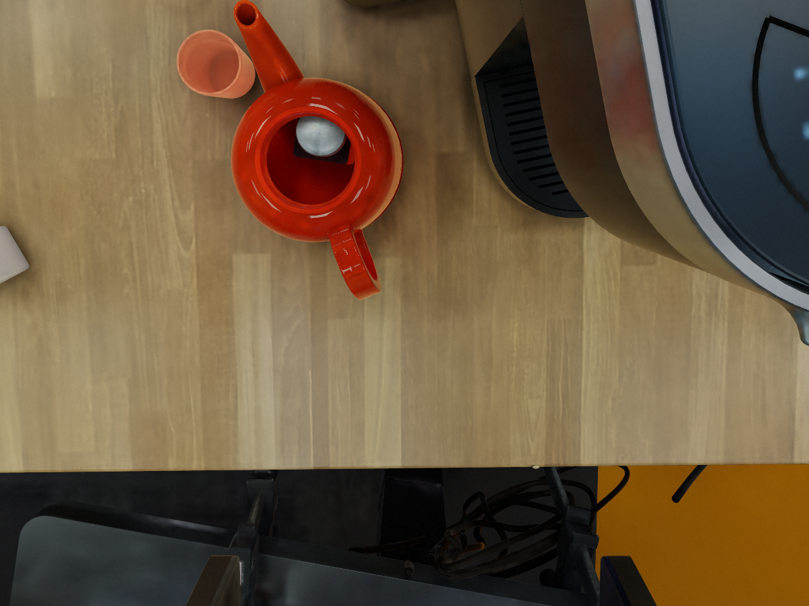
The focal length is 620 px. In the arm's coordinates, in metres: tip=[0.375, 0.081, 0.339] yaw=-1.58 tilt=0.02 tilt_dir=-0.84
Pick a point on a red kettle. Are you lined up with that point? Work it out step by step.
Red kettle: at (263, 165)
Spot straight below the gripper: (409, 304)
Gap right in the picture ≈ -0.088 m
Gap up in the picture ≈ 0.102 m
Picture right, in the arm's axes = (cos(yaw), sin(yaw)) = (cos(-1.58), sin(-1.58)) = (-0.009, -1.000)
Picture up, in the arm's axes = (-sin(yaw), cos(yaw)) = (1.000, -0.009)
Move = gap right × picture right + gap up × picture up = -0.088 × (-0.009, -1.000) + 0.102 × (1.000, -0.009) = (0.103, 0.087) m
New position = tip + move = (0.375, 0.081) + (0.103, 0.087) = (0.478, 0.168) m
Distance to move = √(0.103² + 0.087²) = 0.135 m
Lined up (within 0.02 m)? 0.135 ≥ 0.02, so no
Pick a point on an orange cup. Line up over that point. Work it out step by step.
Orange cup: at (227, 67)
Spot straight below the gripper: (409, 304)
Gap right in the picture ≈ -0.129 m
Gap up in the picture ≈ 0.171 m
Picture right, in the arm's axes = (cos(yaw), sin(yaw)) = (cos(-1.58), sin(-1.58)) = (-0.009, -1.000)
Picture up, in the arm's axes = (-sin(yaw), cos(yaw)) = (1.000, -0.009)
Move = gap right × picture right + gap up × picture up = -0.129 × (-0.009, -1.000) + 0.171 × (1.000, -0.009) = (0.172, 0.127) m
New position = tip + move = (0.375, 0.081) + (0.172, 0.127) = (0.547, 0.208) m
Distance to move = √(0.172² + 0.127²) = 0.214 m
Lined up before the move (within 0.02 m)? 0.214 ≥ 0.02, so no
